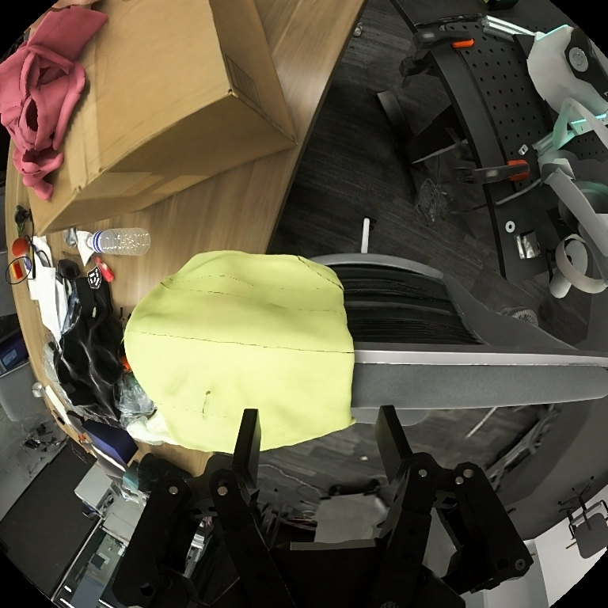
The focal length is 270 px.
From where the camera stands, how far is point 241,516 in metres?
0.07

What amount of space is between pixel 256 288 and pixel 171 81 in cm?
20.2

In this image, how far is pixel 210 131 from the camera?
0.726 feet

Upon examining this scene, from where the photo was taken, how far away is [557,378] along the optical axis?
120 mm

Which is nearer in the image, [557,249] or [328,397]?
[328,397]

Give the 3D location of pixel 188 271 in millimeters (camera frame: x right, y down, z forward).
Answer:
(-110, -31, 239)

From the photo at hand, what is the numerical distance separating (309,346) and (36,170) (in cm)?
34.8

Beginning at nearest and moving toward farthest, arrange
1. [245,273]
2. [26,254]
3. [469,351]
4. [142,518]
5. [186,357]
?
[142,518] → [469,351] → [186,357] → [245,273] → [26,254]

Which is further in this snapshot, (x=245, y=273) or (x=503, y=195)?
(x=503, y=195)

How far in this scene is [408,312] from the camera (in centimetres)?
52.0

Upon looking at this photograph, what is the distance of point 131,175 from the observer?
244mm

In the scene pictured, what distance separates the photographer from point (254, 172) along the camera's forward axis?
420mm

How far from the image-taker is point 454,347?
0.449 feet

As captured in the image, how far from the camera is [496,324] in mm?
375

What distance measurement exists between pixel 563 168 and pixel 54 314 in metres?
1.24

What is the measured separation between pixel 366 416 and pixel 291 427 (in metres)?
0.71

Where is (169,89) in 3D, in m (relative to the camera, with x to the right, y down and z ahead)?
(-0.114, -0.182, 0.156)
